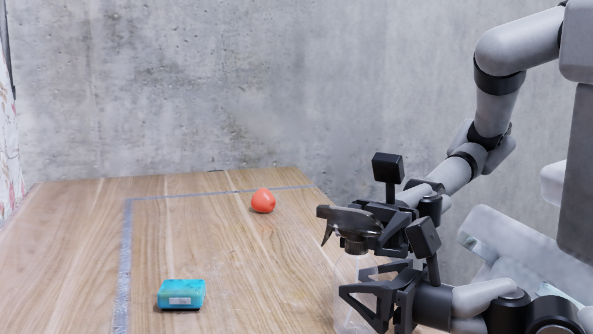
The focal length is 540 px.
### Grasp planning: width of the small turquoise block?
5.2 cm

### How far away does the small turquoise block sit from the point where this was shot?
79.8 cm

### What is the longest measurement of the small turquoise block?
7.3 cm

